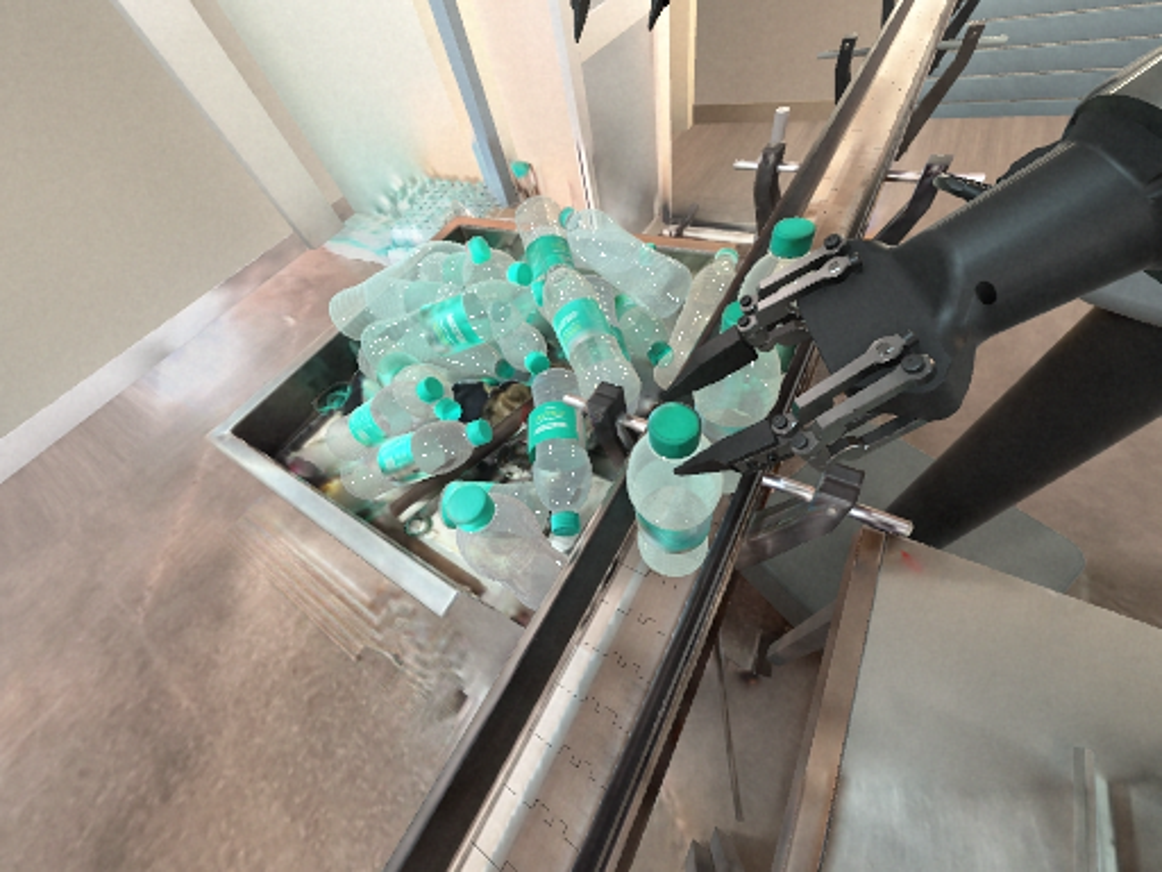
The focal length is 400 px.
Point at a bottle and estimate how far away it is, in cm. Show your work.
Location: (443, 323)
Edges: (363, 352), (533, 296)
Size in the image = sqrt((533 - 363)**2 + (352 - 296)**2) = 179 px
True size ~ 24.3 cm
Distance from the camera = focal length * true size / size in the image = 400 * 24.3 / 179 = 54.3 cm
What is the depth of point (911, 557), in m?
0.47
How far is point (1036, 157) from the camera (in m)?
0.14
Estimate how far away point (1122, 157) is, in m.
0.11
